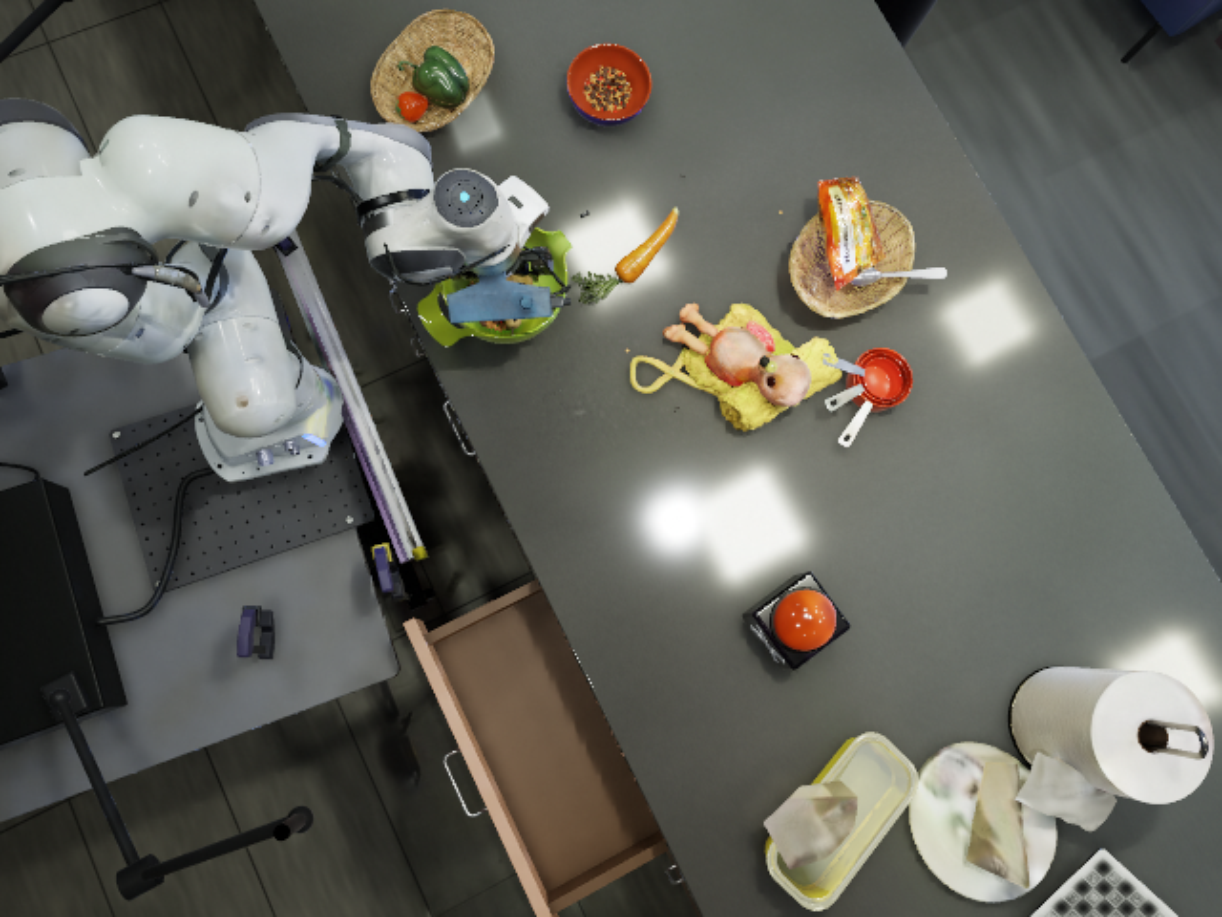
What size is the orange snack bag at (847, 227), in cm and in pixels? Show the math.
Physical size ≈ 15.0 cm
Edge pixels: (834, 180), (860, 274)
Size in the image = √((860 − 834)² + (274 − 180)²) = 98 px
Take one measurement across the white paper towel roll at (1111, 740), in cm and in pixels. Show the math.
Physical size ≈ 19.9 cm
Edge pixels: (1111, 668), (1111, 809)
Size in the image = 809 − 668 = 141 px
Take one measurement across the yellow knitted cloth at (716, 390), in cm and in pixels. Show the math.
Physical size ≈ 23.7 cm
Edge pixels: (634, 358), (778, 414)
Size in the image = √((778 − 634)² + (414 − 358)²) = 155 px
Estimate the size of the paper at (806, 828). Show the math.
Physical size ≈ 12.9 cm
Edge pixels: (781, 854), (848, 787)
Size in the image = √((848 − 781)² + (854 − 787)²) = 95 px
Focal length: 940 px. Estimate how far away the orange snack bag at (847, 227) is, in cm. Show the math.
Distance from the camera = focal length × physical size / size in the image = 940 × 15.0 / 98 = 143.9 cm
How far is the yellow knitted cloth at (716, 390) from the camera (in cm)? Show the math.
Distance from the camera = focal length × physical size / size in the image = 940 × 23.7 / 155 = 143.7 cm
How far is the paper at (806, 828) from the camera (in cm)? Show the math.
Distance from the camera = focal length × physical size / size in the image = 940 × 12.9 / 95 = 127.6 cm
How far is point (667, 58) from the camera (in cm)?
158.3
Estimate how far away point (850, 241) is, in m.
1.447
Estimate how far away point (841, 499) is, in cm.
145.0
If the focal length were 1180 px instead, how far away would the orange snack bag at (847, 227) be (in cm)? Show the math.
Distance from the camera = focal length × physical size / size in the image = 1180 × 15.0 / 98 = 180.6 cm
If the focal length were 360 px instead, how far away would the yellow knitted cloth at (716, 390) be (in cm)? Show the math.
Distance from the camera = focal length × physical size / size in the image = 360 × 23.7 / 155 = 55.0 cm
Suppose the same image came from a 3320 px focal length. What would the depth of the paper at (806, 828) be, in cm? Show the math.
Distance from the camera = focal length × physical size / size in the image = 3320 × 12.9 / 95 = 450.8 cm
